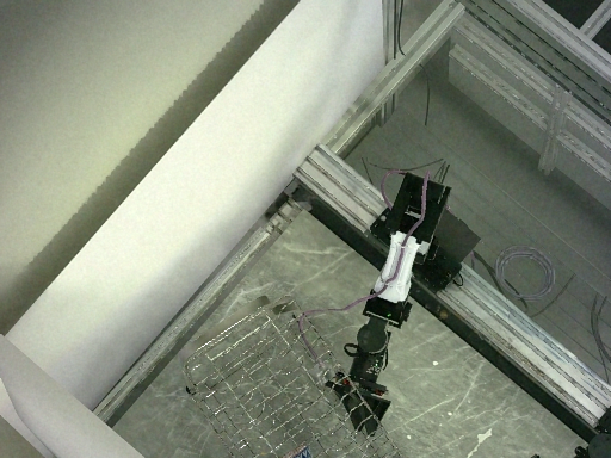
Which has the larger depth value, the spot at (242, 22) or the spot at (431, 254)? The spot at (431, 254)
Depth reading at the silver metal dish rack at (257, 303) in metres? 4.27 m
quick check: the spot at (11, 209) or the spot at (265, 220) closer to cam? The spot at (11, 209)
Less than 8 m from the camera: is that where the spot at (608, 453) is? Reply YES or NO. YES
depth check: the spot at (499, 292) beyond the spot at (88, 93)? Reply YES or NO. YES
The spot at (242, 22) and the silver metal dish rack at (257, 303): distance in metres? 0.60 m
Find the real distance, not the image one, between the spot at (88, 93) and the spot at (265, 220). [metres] 1.33 m
